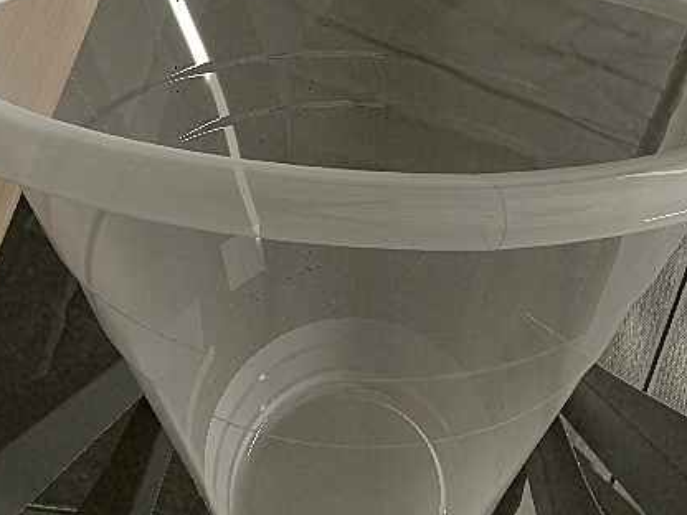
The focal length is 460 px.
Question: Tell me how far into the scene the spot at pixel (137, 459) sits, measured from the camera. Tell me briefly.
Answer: The camera is 0.098 meters from the spot at pixel (137, 459).

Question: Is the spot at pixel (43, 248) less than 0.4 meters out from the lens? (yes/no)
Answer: No

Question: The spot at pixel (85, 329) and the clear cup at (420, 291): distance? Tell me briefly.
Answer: Approximately 0.760 meters.

